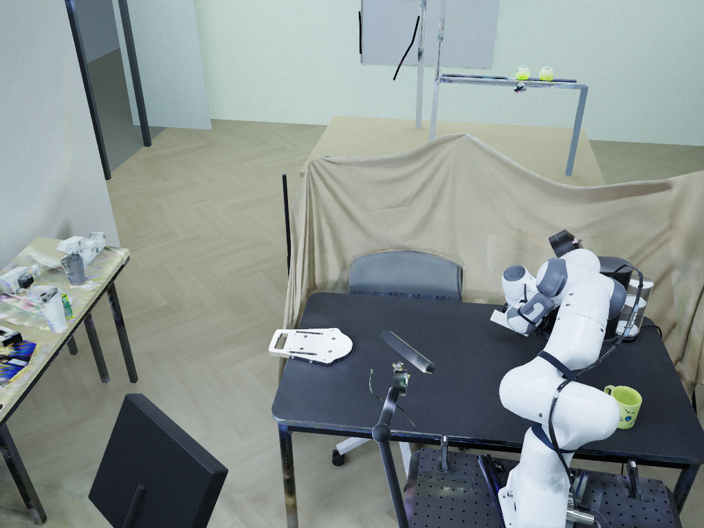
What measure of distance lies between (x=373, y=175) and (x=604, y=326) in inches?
45.79

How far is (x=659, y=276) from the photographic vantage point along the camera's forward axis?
2.411 metres

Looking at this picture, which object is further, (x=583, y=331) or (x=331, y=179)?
(x=331, y=179)

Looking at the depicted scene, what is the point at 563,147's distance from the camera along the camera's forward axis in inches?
144.03

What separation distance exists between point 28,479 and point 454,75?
2.650 m

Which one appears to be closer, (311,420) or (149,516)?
(149,516)

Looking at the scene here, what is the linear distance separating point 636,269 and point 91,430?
7.928 ft

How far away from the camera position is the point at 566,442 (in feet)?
4.468

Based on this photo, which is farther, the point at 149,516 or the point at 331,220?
the point at 331,220

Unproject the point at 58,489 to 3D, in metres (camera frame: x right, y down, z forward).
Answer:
(-1.207, 0.930, 2.575)

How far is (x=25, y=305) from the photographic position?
98.46 inches

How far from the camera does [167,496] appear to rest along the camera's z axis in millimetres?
1280

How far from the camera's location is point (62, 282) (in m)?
2.642

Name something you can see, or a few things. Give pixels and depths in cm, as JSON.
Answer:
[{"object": "metal plate", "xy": [304, 350], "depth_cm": 215.5}]

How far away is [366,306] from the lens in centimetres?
240.4

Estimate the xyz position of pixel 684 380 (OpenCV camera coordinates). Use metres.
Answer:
(1.395, 0.489, 2.626)

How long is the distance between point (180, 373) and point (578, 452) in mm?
2043

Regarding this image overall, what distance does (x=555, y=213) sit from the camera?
7.474 ft
